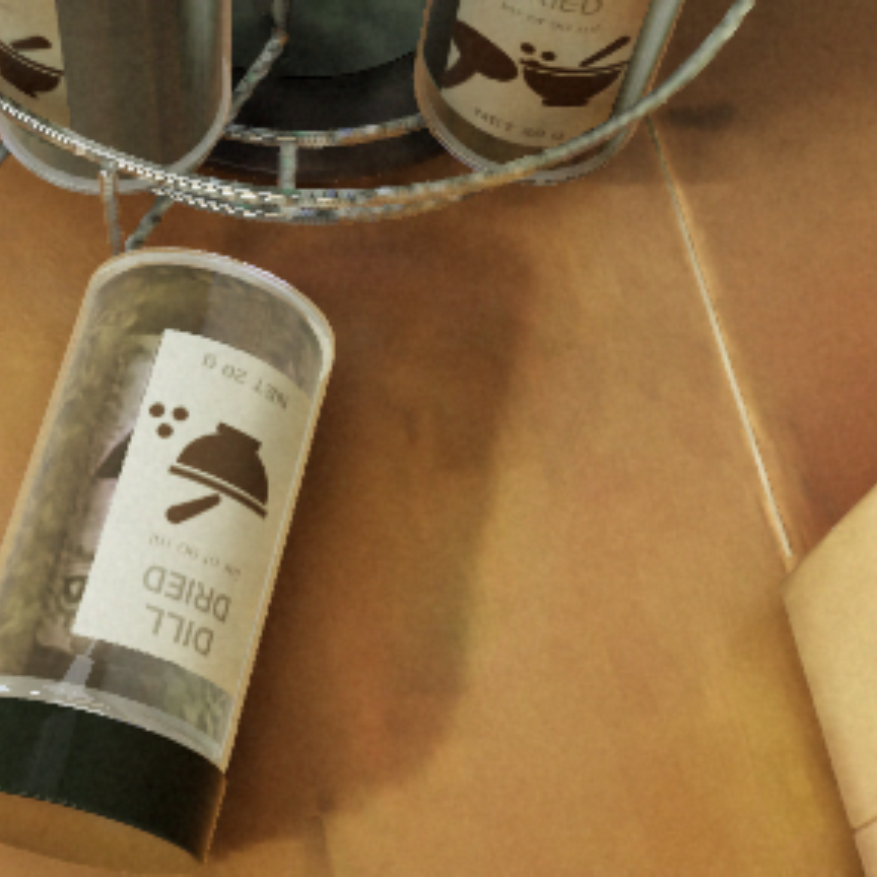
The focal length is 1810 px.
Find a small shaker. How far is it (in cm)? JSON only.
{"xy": [126, 592], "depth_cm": 26.3}
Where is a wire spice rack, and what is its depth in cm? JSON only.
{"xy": [324, 56], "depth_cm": 34.7}
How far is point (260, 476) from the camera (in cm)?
28.0
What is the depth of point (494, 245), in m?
0.345
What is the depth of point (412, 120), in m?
0.333
